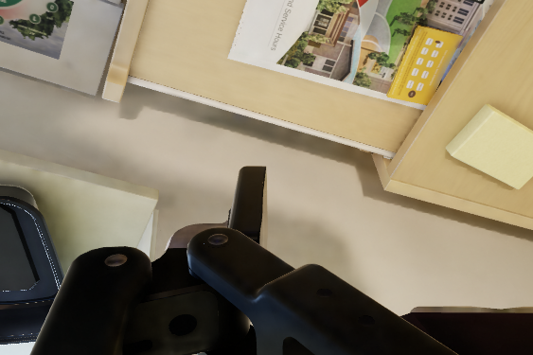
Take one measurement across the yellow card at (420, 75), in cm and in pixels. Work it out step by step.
Physical size ≈ 8.7 cm
Endpoints: (409, 101), (440, 30)
Size in the image = √((440 - 409)² + (101 - 30)²) = 77 px
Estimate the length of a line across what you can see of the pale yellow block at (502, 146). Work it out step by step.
Physical size ≈ 7.2 cm
Endpoints: (486, 174), (518, 122)
Size in the image = √((518 - 486)² + (174 - 122)²) = 61 px
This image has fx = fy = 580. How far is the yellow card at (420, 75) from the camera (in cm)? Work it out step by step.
Distance = focal length × physical size / size in the image = 580 × 8.7 / 77 = 65.5 cm
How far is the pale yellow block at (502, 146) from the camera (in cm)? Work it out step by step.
Distance = focal length × physical size / size in the image = 580 × 7.2 / 61 = 68.5 cm
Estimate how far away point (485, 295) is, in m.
0.800
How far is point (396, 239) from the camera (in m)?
0.800
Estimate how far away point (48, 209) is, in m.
0.601
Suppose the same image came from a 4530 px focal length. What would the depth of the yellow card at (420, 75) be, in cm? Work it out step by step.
Distance = focal length × physical size / size in the image = 4530 × 8.7 / 77 = 511.8 cm
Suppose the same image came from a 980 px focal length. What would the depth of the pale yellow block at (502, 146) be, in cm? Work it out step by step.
Distance = focal length × physical size / size in the image = 980 × 7.2 / 61 = 115.7 cm
